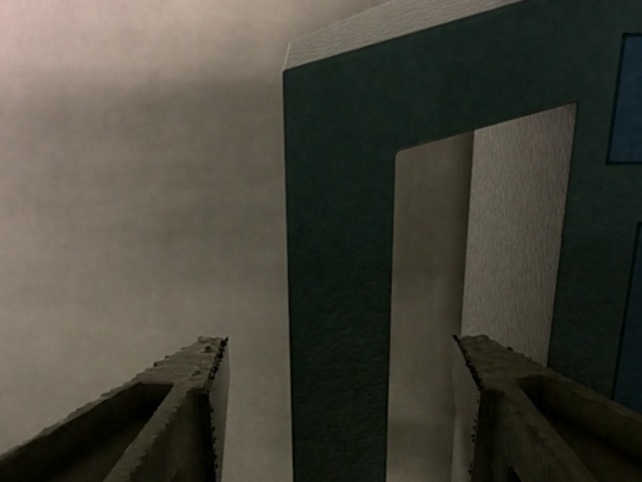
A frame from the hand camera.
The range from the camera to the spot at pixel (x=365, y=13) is 12.9 centimetres.
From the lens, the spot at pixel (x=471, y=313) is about 19.1 centimetres away.
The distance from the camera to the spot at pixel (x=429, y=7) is 11.8 centimetres.
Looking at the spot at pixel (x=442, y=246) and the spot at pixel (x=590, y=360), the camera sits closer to the spot at pixel (x=590, y=360).
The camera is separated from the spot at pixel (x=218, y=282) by 20.9 centimetres.
